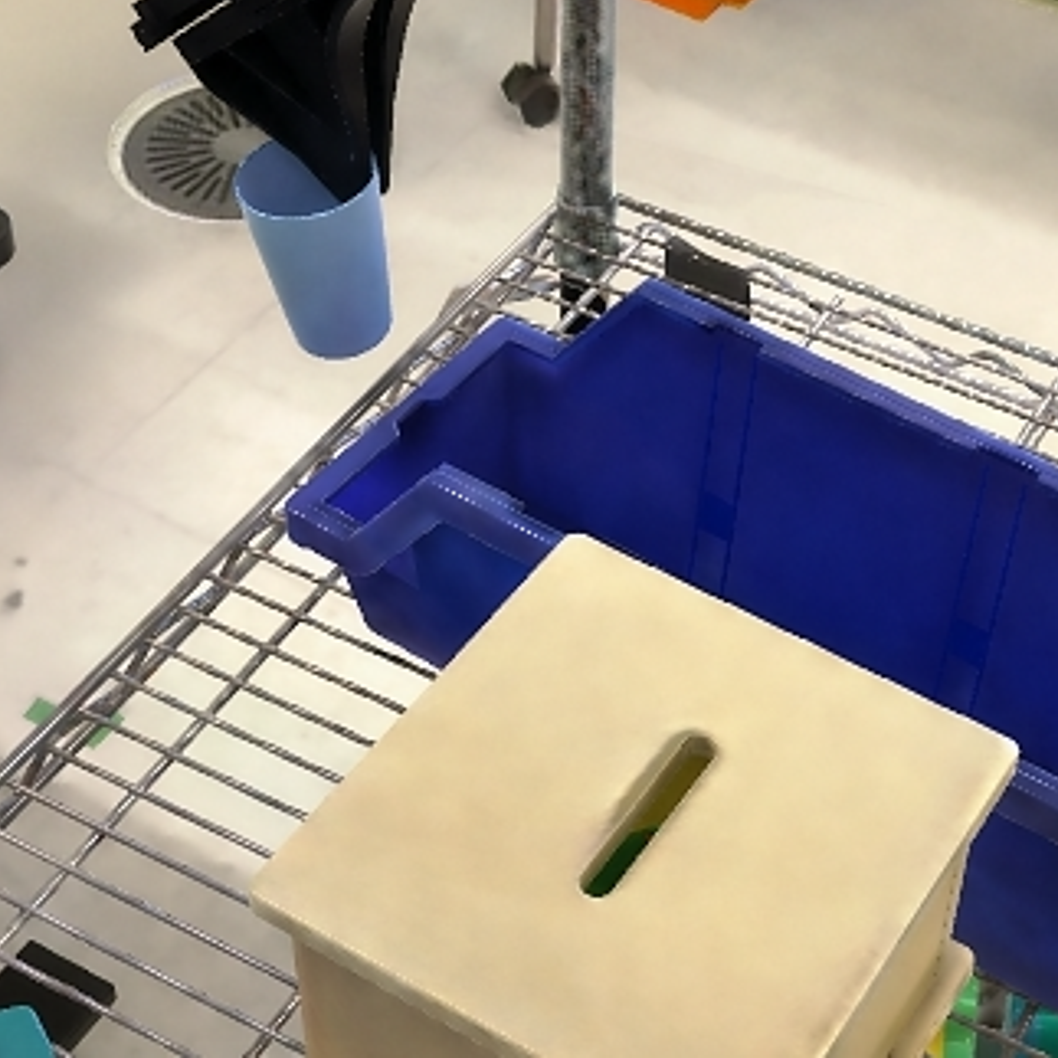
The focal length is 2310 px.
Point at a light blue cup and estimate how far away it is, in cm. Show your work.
Position in the image: (312, 263)
Opposite edges: (260, 255), (386, 242)
Size in pixels = sqrt((386 - 260)**2 + (255 - 242)**2) = 127 px
Physical size ~ 4.4 cm
Depth = focal length * physical size / size in pixels = 2310 * 4.4 / 127 = 80.0 cm
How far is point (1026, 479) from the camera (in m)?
0.84
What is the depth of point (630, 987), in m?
0.57
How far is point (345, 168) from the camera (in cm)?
80.8
